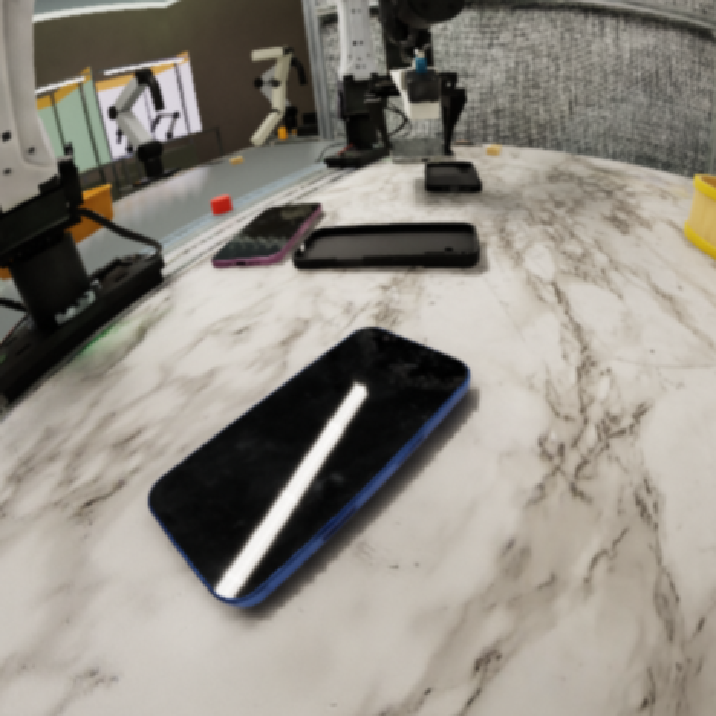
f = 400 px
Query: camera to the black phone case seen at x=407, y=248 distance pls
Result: 31.8 cm
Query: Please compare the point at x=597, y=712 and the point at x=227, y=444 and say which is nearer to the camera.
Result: The point at x=597, y=712
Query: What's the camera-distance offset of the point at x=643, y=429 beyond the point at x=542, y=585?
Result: 4.3 cm
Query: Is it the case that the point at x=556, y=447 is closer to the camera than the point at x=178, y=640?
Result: Nope
